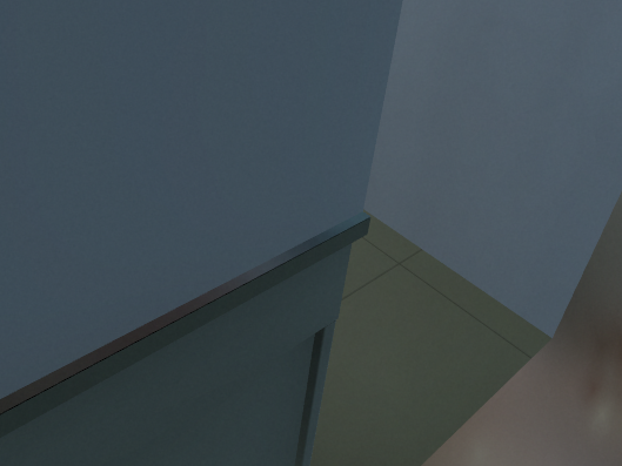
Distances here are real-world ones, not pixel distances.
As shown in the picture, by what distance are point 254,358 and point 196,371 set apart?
0.250 feet

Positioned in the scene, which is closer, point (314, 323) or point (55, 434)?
point (55, 434)

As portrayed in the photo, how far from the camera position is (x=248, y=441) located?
780 millimetres

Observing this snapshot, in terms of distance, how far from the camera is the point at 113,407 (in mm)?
539

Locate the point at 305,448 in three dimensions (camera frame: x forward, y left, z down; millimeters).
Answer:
(881, 7, 291)

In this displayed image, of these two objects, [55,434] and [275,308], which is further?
[275,308]

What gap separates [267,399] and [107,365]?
0.300m

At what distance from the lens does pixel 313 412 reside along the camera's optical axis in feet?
2.738

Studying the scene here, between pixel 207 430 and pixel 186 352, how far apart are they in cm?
16.4

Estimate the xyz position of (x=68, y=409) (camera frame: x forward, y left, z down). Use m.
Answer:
(0.502, 0.181, 0.132)

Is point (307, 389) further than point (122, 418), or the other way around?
point (307, 389)

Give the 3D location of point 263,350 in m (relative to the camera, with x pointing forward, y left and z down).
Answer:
(0.662, 0.047, 0.119)

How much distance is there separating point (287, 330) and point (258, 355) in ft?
0.129

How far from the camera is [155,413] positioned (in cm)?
58.6

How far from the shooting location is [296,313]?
670 millimetres

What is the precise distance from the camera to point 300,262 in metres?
0.602

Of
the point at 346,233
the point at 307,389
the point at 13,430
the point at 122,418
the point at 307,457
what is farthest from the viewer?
the point at 307,457

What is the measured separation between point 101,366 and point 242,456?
0.354m

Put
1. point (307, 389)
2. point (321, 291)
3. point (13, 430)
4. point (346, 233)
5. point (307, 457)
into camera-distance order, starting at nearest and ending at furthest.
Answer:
point (13, 430)
point (346, 233)
point (321, 291)
point (307, 389)
point (307, 457)

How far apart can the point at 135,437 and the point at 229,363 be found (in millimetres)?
103

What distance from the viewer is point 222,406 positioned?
692 mm

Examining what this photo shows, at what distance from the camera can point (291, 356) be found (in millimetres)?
741

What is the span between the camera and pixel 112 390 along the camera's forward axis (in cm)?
52.6
